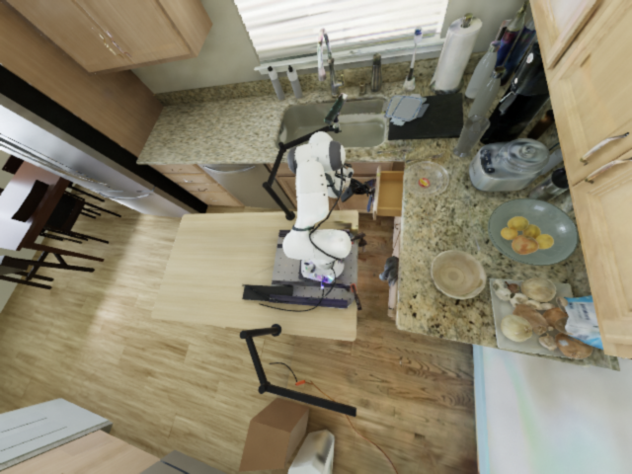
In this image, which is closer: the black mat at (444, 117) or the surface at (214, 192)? black mat at (444, 117)
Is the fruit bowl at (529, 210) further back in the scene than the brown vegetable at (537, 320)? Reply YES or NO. YES.
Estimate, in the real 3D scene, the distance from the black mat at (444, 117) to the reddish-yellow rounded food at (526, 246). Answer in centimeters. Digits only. 82
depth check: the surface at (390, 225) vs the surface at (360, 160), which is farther surface at (390, 225)
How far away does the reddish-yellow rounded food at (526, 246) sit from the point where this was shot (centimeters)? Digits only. 88
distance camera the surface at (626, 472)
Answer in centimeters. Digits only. 65
